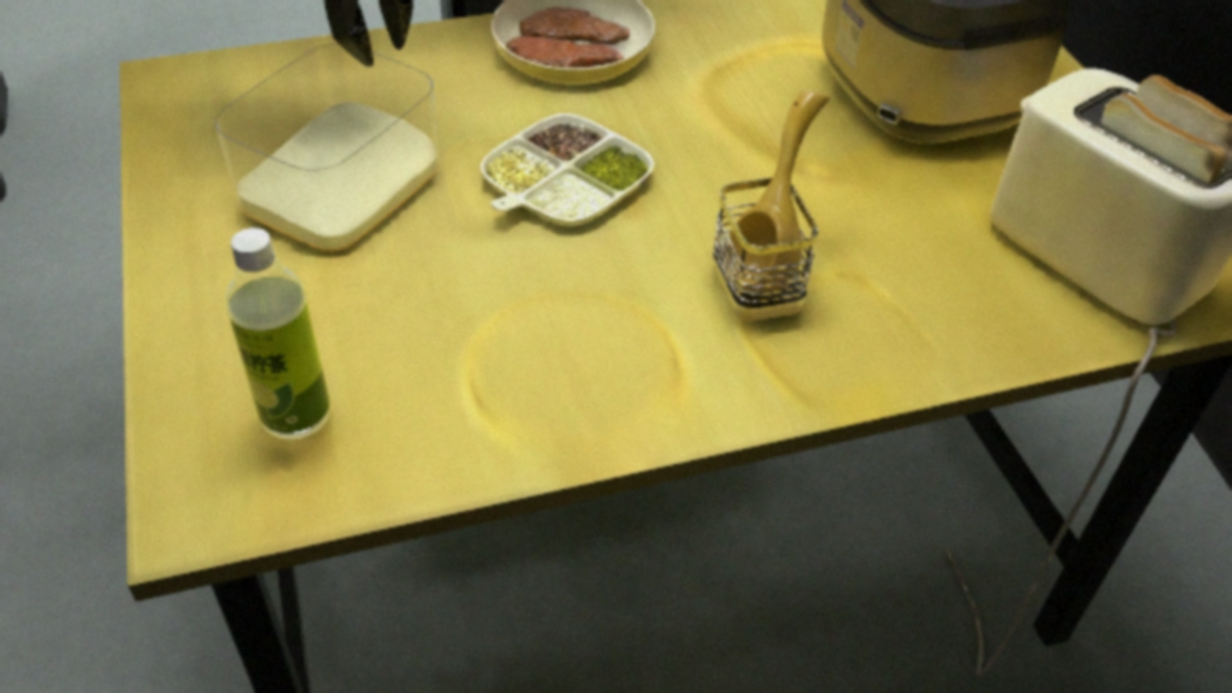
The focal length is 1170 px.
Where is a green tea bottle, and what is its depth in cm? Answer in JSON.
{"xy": [268, 333], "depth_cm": 96.1}
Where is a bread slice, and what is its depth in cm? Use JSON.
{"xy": [1163, 133], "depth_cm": 111.4}
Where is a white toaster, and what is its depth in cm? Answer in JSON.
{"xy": [1129, 245], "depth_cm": 114.8}
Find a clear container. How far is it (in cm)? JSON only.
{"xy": [391, 87], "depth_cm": 131.8}
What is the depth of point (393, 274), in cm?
122.3
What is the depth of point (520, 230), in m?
1.277
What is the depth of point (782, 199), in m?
1.157
